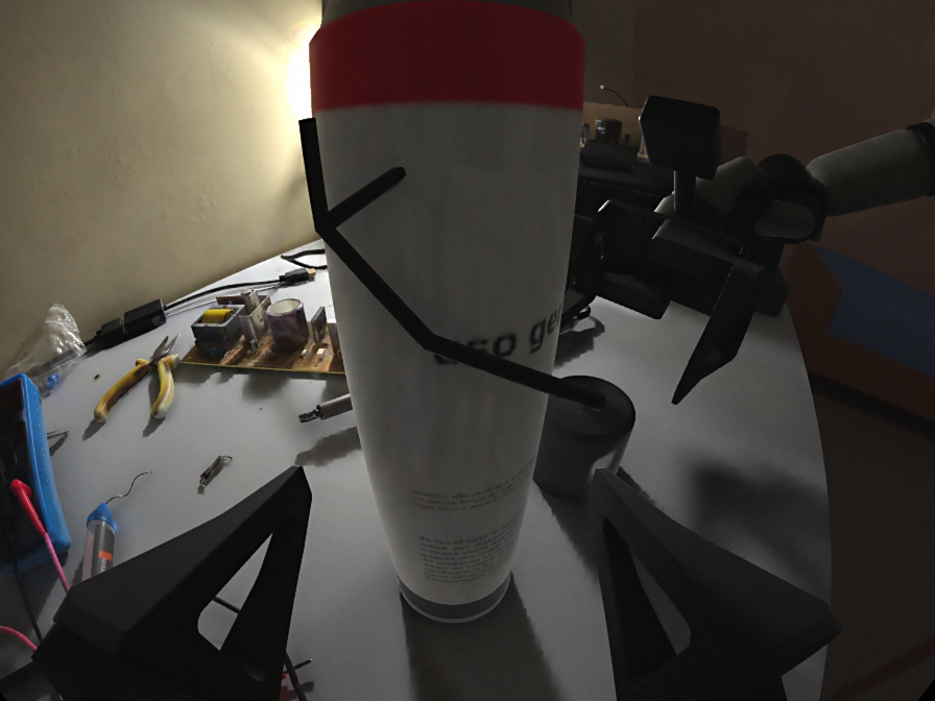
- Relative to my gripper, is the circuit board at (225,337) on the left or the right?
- left
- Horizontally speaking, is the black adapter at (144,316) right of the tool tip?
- no
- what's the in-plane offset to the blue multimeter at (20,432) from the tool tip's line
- 275 millimeters left, 30 millimeters down
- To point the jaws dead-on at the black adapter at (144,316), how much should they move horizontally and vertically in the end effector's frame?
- 345 millimeters left, 49 millimeters down
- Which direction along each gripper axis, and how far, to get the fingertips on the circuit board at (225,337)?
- 202 millimeters left, 52 millimeters down, 199 millimeters forward
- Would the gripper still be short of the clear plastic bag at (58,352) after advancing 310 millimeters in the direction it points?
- no
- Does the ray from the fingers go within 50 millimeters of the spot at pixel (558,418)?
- no
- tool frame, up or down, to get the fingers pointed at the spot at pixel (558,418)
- down
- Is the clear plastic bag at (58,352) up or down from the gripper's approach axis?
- down
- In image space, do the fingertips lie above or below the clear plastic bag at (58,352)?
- below
